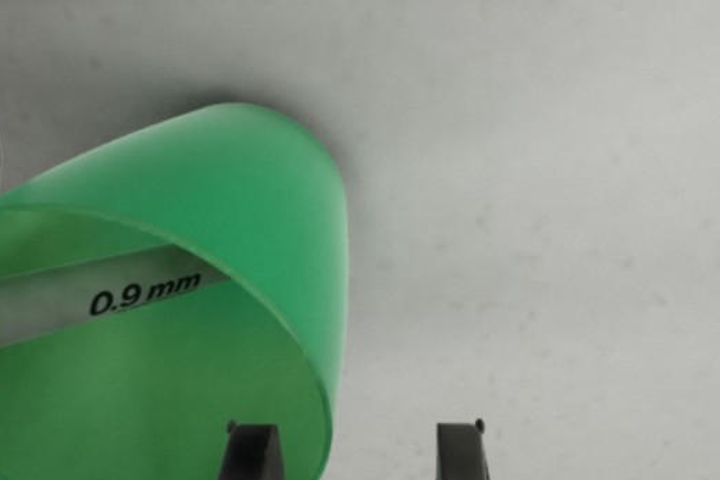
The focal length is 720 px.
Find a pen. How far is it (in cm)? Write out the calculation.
Pixel: (170, 263)
Endpoints: (95, 257), (111, 314)
Span in pixels = √((111 - 95)² + (314 - 257)²) = 59 px
Real span ≈ 1.1 cm
Depth = focal length · real span / span in pixels = 720 · 1.1 / 59 = 13.4 cm
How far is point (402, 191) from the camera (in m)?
0.186
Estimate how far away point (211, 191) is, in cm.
12.1
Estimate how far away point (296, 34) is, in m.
0.168
